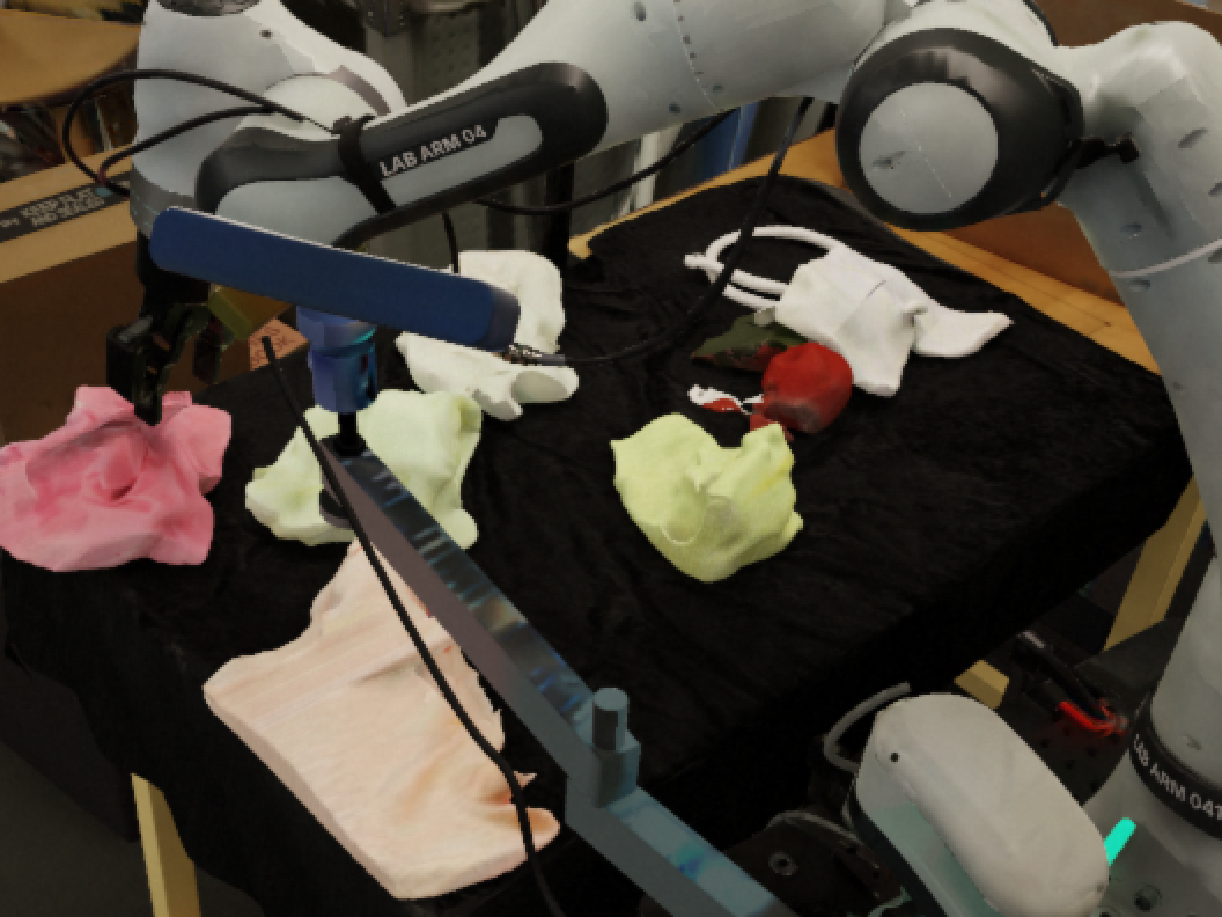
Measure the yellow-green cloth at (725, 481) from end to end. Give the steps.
Physical size ≈ 14.2 cm
Edges: (636, 524), (791, 451)
Apparent size = √((791 − 636)² + (524 − 451)²) = 171 px
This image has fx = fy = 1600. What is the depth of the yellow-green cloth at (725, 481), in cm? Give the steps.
Depth = focal length × physical size / apparent size = 1600 × 14.2 / 171 = 132.9 cm
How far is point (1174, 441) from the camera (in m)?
1.48
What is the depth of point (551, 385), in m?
1.47
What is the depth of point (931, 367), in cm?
155.6
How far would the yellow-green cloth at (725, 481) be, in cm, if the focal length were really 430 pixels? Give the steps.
Depth = focal length × physical size / apparent size = 430 × 14.2 / 171 = 35.7 cm
